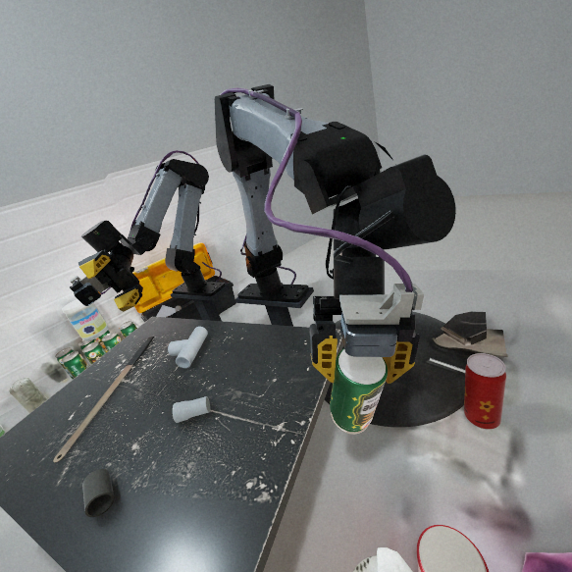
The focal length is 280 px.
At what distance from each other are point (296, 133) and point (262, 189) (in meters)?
0.249

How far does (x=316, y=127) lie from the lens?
1.039 ft

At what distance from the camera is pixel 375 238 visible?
0.870ft

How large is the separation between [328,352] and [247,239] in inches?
15.95

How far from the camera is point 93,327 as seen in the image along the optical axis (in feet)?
3.289

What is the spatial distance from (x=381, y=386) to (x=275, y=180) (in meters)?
0.240

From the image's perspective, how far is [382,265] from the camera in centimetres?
30.5

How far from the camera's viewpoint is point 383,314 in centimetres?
24.0

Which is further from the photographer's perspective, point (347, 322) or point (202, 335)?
point (202, 335)

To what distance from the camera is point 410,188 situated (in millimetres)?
223

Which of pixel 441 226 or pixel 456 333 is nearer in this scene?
pixel 441 226

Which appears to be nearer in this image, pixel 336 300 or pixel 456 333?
pixel 336 300

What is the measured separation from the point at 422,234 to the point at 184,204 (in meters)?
0.746

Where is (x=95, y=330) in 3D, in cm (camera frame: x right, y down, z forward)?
(-70.7, 16.2, 100.9)

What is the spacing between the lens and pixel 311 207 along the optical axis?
31.5 cm

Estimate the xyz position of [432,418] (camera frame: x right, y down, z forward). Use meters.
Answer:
(0.293, 0.266, 0.574)

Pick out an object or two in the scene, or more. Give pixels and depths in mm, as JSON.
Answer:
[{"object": "red can", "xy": [490, 393], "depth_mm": 492}]

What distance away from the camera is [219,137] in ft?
1.524
